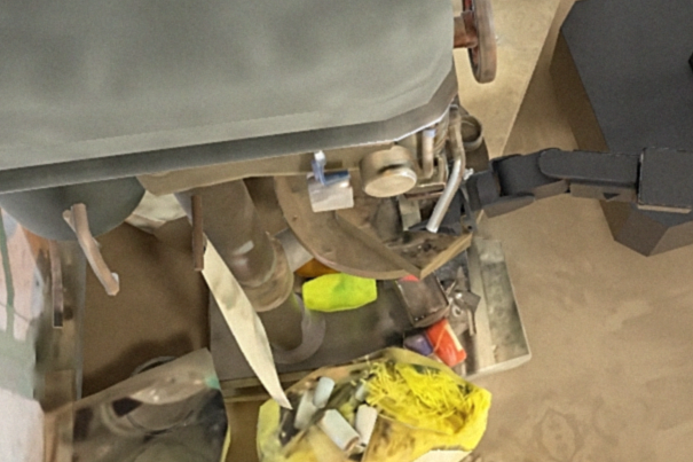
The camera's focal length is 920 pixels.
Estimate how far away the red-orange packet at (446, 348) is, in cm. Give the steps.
Real span ≈ 9.7 cm
Edges: (432, 323), (455, 364)
Span in pixels = sqrt((455 - 432)^2 + (364 - 323)^2) = 47 px
Distance from the camera = focal length * real span / span in pixels = 920 * 9.7 / 47 = 189.9 cm
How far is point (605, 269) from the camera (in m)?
2.223
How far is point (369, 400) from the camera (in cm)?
171.4
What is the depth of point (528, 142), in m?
2.349
